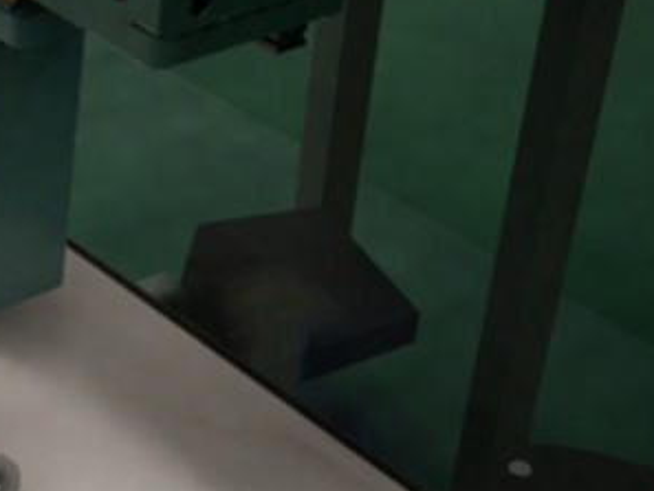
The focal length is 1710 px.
How far does pixel (256, 351) lie from the point of view of this shot?

approximately 4.3ft

For the log: distance between pixel (586, 5) and pixel (287, 329)?

approximately 1.1ft

distance camera pixel (346, 5)

approximately 4.8ft

Camera distance of pixel (287, 329)?

approximately 4.4ft

Need depth of pixel (545, 307) from the camera.

approximately 4.6ft

State how much farther from the camera pixel (586, 5) is than pixel (23, 210).

approximately 3.0ft

